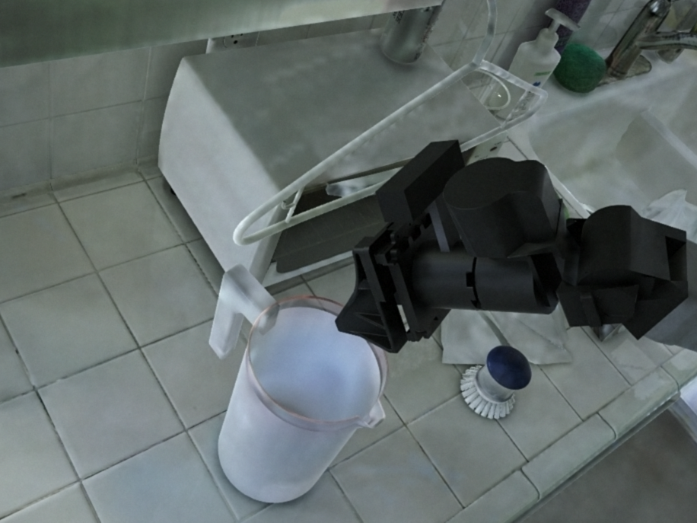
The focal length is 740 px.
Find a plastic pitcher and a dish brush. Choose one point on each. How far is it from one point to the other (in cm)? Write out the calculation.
Plastic pitcher: pixel (296, 416), depth ≈ 61.0 cm
Dish brush: pixel (489, 398), depth ≈ 90.2 cm
Difference in the image plane ≈ 20.5 cm
Depth difference = 90.2 - 61.0 = 29.2 cm
Total distance = √(difference in the image plane² + depth difference²) = √(20.5² + 29.2²) = 35.7 cm
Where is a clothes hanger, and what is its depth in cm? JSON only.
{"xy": [493, 12], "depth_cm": 57.8}
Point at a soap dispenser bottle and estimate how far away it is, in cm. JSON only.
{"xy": [529, 62], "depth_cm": 124.2}
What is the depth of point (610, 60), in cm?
153.1
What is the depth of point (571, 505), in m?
1.938
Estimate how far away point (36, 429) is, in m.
0.733
